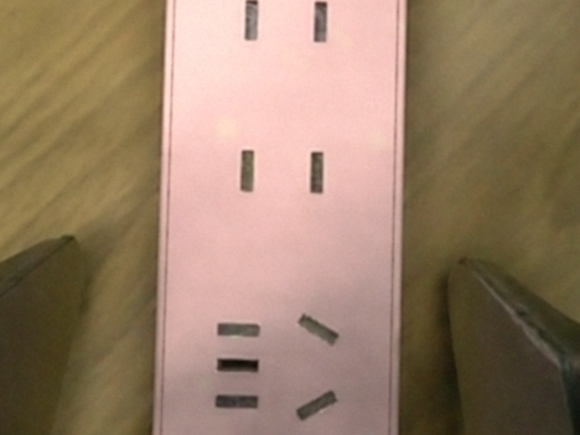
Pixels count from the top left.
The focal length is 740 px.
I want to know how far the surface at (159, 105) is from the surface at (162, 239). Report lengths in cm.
approx. 4.3 cm

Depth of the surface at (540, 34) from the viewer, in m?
approx. 0.165 m

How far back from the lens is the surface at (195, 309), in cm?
approx. 13.3 cm

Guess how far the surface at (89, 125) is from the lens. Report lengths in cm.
approx. 16.5 cm

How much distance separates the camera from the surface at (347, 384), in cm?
approx. 13.1 cm

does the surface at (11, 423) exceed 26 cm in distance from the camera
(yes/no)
no

